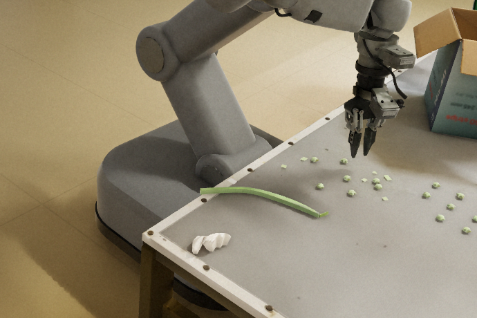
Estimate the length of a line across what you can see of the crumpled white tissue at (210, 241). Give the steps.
True size: about 6.6 cm
Edge pixels: (192, 245), (229, 239)
Apparent size = sqrt((229 - 192)^2 + (245 - 239)^2) = 37 px
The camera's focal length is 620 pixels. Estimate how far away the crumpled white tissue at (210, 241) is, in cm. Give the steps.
Depth = focal length * true size / apparent size = 620 * 6.6 / 37 = 110.6 cm
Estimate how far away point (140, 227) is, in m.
1.65
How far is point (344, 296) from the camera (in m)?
0.98
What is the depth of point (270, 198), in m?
1.18
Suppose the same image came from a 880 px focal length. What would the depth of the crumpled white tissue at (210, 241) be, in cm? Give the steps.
Depth = focal length * true size / apparent size = 880 * 6.6 / 37 = 157.0 cm
